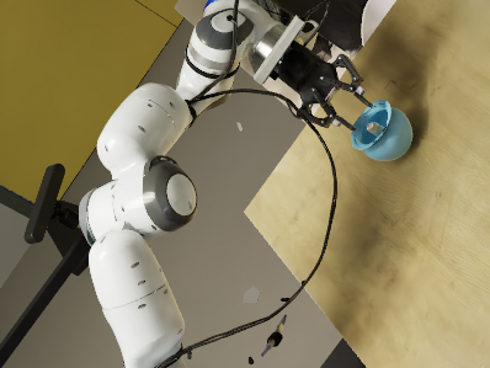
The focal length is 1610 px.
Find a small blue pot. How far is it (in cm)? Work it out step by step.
Location: (392, 122)
Edges: (368, 156), (398, 109)
Apparent size = √((398 - 368)² + (156 - 109)²) = 56 px
Actual size ≈ 9.9 cm
Distance from the camera = focal length · actual size / apparent size = 1610 · 9.9 / 56 = 284.6 cm
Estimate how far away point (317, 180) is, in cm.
307.4
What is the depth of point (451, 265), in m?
2.62
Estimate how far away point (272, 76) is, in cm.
283.6
